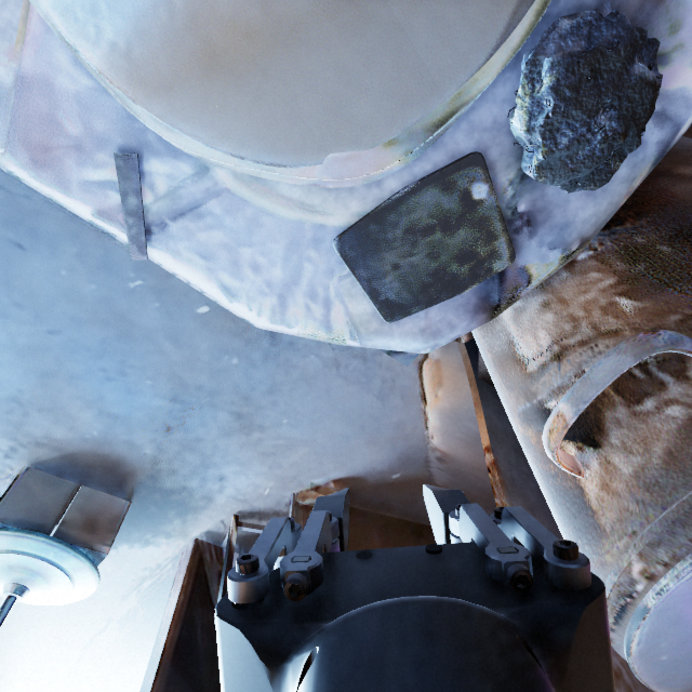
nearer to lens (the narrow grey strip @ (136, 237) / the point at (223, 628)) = The point at (223, 628).
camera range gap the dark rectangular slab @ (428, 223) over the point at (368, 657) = 341 millimeters.
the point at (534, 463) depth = 451 millimeters.
